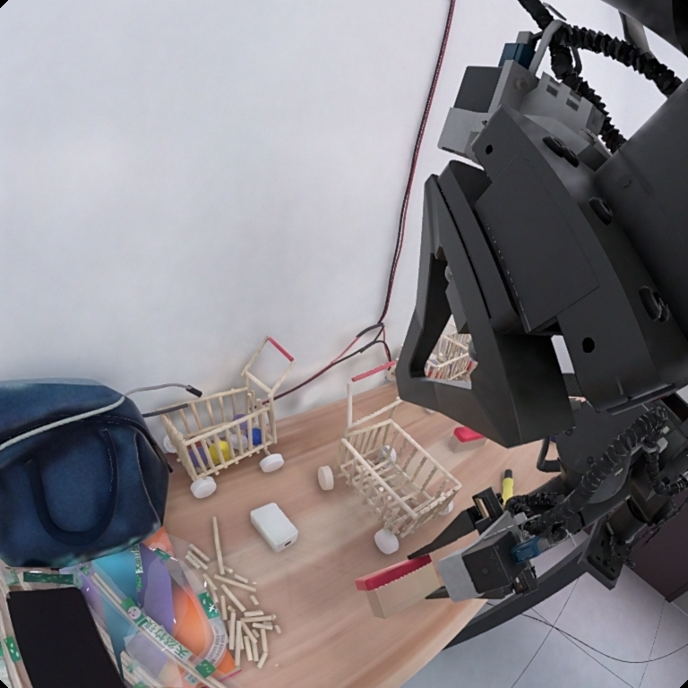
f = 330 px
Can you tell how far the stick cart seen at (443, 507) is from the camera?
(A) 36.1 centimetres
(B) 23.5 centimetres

A

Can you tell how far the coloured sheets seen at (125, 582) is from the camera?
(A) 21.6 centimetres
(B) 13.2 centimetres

A

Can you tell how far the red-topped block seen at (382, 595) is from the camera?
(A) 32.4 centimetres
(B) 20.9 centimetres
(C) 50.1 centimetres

B

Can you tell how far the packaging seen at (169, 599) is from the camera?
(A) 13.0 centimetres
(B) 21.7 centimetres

B

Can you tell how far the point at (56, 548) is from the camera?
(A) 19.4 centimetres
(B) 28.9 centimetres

A

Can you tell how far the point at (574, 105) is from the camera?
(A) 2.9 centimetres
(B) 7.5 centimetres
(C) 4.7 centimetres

B

